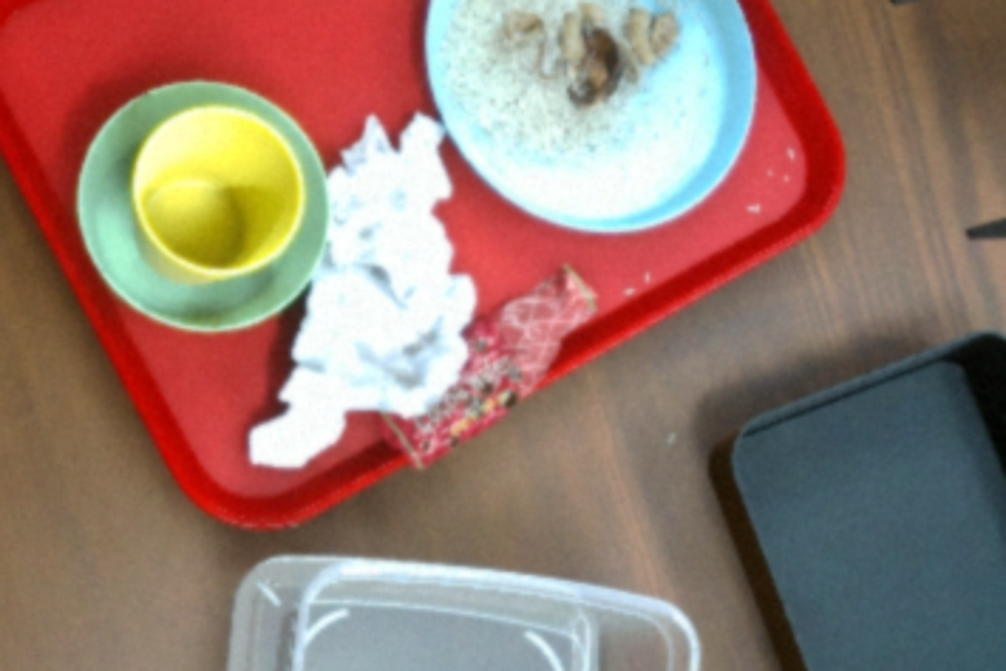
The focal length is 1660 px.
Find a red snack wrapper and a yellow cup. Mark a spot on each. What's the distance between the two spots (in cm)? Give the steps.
Red snack wrapper: pixel (520, 366), depth ≈ 83.1 cm
Yellow cup: pixel (233, 182), depth ≈ 80.8 cm
Gap in the image plane ≈ 16.8 cm
Depth gap = 83.1 - 80.8 = 2.3 cm
Total distance = √(gap in the image plane² + depth gap²) = √(16.8² + 2.3²) = 17.0 cm
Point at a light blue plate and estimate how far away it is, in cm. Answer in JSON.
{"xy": [729, 114], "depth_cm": 89.8}
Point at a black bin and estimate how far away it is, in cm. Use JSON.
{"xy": [993, 553], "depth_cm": 90.4}
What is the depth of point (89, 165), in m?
0.766
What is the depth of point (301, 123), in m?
0.843
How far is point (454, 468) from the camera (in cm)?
83.7
